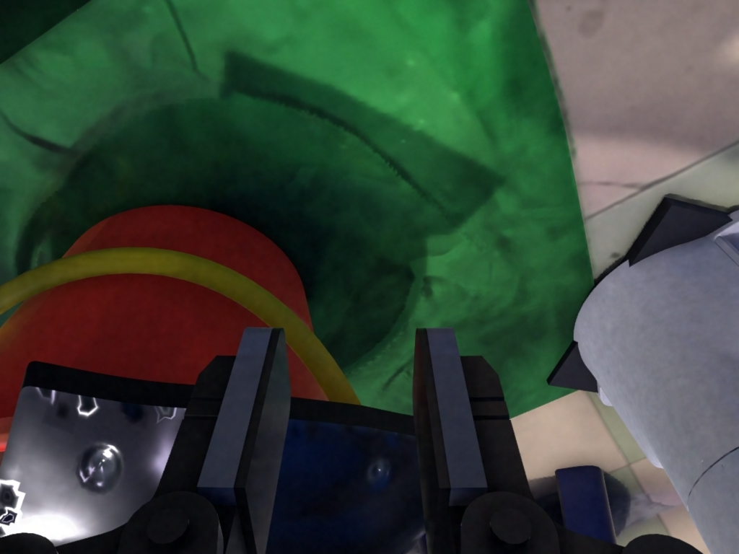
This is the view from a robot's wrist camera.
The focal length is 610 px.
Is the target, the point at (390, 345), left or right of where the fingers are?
right
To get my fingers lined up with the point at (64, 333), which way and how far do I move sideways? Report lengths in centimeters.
left: 12.0
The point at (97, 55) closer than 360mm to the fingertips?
Yes
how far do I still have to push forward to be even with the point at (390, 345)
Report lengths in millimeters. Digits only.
256
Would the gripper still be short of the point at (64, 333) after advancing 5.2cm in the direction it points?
Yes
